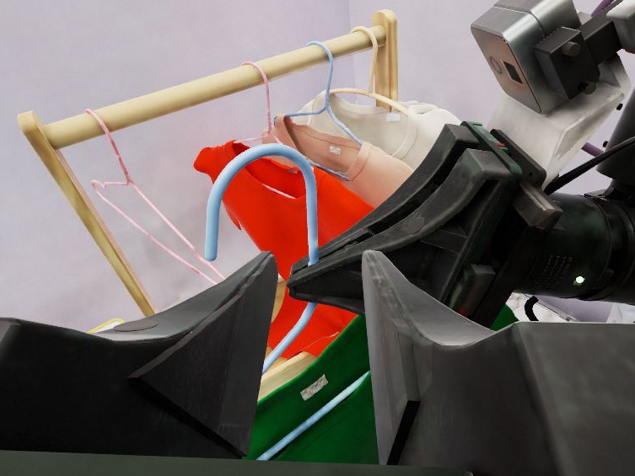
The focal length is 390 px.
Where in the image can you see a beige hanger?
[338, 90]

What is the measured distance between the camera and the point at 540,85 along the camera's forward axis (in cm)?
15.4

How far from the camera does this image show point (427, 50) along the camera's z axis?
0.83 m

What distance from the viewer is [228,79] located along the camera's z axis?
20.80 inches

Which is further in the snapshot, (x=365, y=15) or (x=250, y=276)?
(x=365, y=15)

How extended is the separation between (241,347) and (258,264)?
0.03 m

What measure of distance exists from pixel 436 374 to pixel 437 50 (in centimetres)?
88.6

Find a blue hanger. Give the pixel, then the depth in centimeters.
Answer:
(213, 222), 15.9 centimeters

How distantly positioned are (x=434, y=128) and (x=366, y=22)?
1.518 ft

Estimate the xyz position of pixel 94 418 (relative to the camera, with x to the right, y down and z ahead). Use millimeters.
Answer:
(-27, 22, 48)

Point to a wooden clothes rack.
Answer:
(88, 125)

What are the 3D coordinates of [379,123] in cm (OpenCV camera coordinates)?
(11.4, -21.2, 71.4)

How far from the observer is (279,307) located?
3.105ft

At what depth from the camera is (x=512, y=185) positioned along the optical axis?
15.7 cm

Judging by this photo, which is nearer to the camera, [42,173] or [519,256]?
[519,256]

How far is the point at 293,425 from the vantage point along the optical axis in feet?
0.99

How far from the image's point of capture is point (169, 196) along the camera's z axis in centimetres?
88.1

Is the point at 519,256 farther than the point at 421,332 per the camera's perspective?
Yes

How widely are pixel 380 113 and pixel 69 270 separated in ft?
2.34

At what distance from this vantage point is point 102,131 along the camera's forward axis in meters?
0.49
